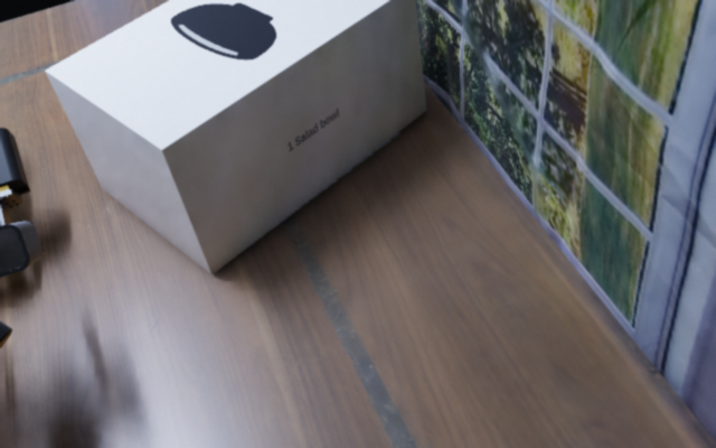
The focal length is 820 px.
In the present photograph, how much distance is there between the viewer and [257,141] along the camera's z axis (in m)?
0.943

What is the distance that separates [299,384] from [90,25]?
92.0cm

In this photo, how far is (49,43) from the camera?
145.3 cm

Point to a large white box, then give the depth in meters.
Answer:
[169, 140], 0.859 meters

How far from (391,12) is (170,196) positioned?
0.353 metres

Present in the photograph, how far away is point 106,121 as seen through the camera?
0.931 m

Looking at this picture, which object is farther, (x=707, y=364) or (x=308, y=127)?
(x=308, y=127)

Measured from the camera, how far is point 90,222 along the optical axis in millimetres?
1090

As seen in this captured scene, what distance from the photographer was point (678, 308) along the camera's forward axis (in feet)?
2.414

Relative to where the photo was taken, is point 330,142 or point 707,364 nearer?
point 707,364

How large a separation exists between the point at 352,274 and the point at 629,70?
1.336 feet

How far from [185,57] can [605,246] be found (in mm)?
528

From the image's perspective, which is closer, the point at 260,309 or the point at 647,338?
the point at 647,338

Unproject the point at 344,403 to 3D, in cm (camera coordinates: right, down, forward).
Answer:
(-1.4, 18.3, 83.2)

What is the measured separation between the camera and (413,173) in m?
1.068

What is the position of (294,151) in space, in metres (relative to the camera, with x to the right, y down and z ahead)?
(-0.077, -0.088, 0.995)

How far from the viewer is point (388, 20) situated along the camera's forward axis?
3.322 feet

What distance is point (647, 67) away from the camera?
65.5 cm
